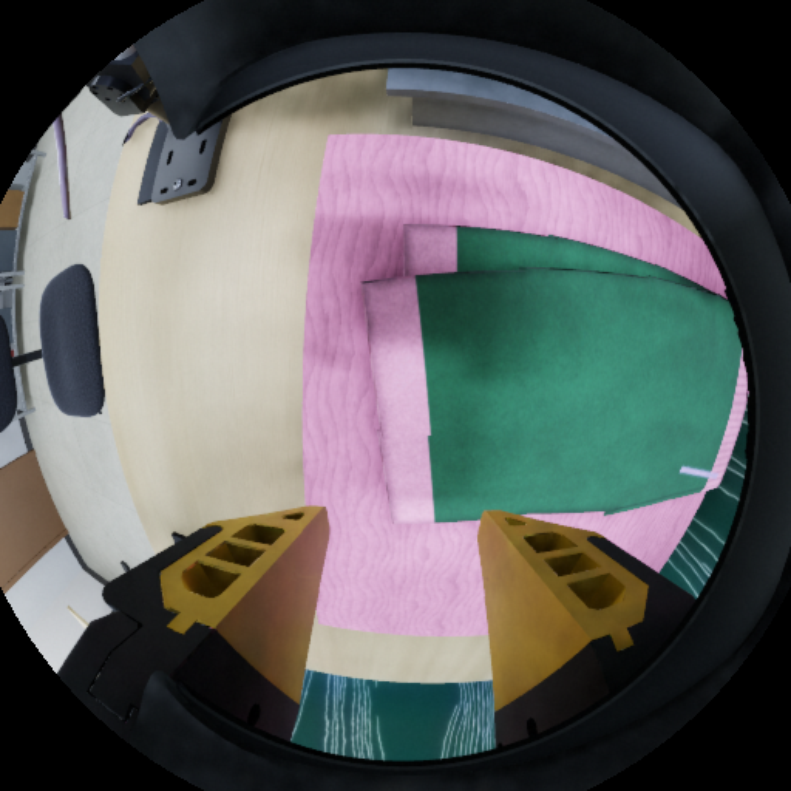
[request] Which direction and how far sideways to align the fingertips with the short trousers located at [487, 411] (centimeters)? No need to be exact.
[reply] Right by 4 centimeters
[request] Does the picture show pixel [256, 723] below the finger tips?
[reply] Yes
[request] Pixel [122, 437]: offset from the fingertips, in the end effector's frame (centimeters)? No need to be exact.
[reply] Left by 33 centimeters, down by 7 centimeters, forward by 14 centimeters
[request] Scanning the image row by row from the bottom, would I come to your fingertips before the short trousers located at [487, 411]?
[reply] Yes
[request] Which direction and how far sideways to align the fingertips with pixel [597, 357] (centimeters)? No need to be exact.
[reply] Right by 10 centimeters
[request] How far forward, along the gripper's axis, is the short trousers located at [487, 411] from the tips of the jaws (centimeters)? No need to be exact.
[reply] 6 centimeters
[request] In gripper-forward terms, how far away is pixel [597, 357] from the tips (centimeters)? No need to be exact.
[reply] 6 centimeters
